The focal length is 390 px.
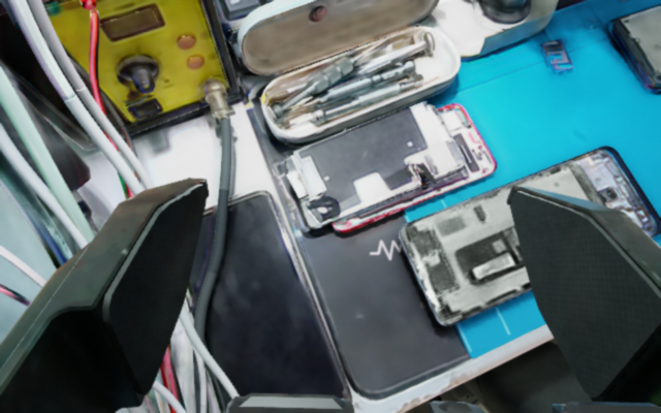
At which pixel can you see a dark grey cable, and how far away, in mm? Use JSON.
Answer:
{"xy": [200, 322], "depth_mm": 254}

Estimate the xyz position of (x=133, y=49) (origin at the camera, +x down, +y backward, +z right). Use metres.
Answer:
(-0.096, -0.239, -0.120)

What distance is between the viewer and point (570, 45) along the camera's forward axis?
347mm

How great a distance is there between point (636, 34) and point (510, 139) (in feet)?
0.500

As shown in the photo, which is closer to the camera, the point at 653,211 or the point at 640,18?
the point at 653,211

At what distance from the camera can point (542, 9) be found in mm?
333

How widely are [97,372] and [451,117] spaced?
0.303m

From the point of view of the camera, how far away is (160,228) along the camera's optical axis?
0.250ft

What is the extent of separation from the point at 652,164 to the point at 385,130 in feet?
0.717

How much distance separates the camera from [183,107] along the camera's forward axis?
0.999ft

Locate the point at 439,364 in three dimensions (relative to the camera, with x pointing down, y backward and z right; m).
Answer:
(0.108, -0.269, 0.075)

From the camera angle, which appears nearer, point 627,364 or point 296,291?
point 627,364

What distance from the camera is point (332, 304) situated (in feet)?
0.913

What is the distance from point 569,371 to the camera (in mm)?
354

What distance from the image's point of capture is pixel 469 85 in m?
0.332

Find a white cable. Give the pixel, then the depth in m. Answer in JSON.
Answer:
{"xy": [34, 37], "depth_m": 0.095}

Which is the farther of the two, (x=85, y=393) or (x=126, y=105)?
(x=126, y=105)

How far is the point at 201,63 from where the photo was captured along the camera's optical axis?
0.274 metres

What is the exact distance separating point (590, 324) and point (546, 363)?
35.6cm
